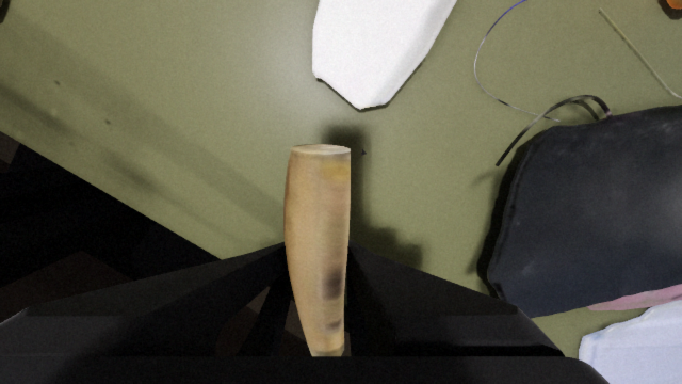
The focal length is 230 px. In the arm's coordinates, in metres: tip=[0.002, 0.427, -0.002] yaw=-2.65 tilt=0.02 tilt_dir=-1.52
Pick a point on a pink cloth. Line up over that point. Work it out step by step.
Pink cloth: at (650, 299)
Going straight down, the gripper lands at: (327, 207)
Error right in the image ≈ 0.260 m
Error up in the image ≈ -0.079 m
Image right, in the arm's axes = (cos(yaw), sin(yaw)) = (cos(-2.65), sin(-2.65)) = (-0.882, -0.472)
Image up, in the arm's axes = (-sin(yaw), cos(yaw)) = (0.472, -0.882)
Move = error right × image right + error up × image up = 0.260 × (-0.882, -0.472) + (-0.079) × (0.472, -0.882) = (-0.267, -0.053) m
New position = tip + move = (0.002, 0.427) + (-0.267, -0.053) = (-0.265, 0.374) m
Length of the move = √((-0.267)² + (-0.053)²) = 0.272 m
Lined up before moving (within 0.02 m)? 0.272 ≥ 0.02, so no
